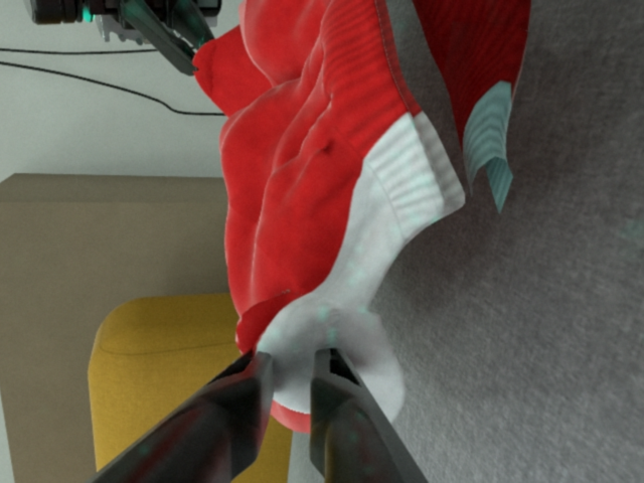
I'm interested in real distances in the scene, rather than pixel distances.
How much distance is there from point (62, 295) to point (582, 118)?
1012 millimetres

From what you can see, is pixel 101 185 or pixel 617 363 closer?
pixel 617 363

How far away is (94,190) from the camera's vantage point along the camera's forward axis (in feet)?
3.292

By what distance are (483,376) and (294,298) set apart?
0.535ft

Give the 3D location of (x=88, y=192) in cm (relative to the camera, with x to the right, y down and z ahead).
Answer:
(-49.1, -10.2, 98.3)

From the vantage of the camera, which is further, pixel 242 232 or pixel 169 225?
pixel 169 225

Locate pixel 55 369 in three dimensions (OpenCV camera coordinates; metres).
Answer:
(-0.566, 0.274, 0.999)

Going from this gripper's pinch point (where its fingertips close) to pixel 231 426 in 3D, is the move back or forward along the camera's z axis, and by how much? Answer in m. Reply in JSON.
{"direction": "back", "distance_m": 0.035}

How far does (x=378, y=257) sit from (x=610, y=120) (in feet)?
0.413

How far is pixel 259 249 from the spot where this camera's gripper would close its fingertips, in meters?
0.030

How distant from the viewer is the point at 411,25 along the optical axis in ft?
1.031

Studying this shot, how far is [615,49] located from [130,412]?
814 mm

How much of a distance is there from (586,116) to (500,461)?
163 mm

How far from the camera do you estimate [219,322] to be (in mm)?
818

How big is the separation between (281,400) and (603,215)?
138 mm

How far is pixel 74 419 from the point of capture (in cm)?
104.8

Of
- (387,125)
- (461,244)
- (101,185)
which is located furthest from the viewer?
(101,185)

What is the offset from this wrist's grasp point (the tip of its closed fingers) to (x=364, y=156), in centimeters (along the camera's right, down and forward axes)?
(1.5, -4.9, -0.9)

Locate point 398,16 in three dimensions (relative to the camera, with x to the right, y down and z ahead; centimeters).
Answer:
(5.6, -16.4, 33.4)

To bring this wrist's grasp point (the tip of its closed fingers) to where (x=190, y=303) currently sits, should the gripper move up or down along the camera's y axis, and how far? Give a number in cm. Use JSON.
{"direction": "down", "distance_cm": 8.7}

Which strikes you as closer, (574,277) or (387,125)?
(387,125)

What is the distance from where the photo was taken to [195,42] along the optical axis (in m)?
0.301

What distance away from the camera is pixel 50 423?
40.70 inches

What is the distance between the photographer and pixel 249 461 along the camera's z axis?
0.079m

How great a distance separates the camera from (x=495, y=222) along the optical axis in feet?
0.724

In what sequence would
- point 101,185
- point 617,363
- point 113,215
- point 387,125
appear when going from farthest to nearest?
1. point 101,185
2. point 113,215
3. point 617,363
4. point 387,125

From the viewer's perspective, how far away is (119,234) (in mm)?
950
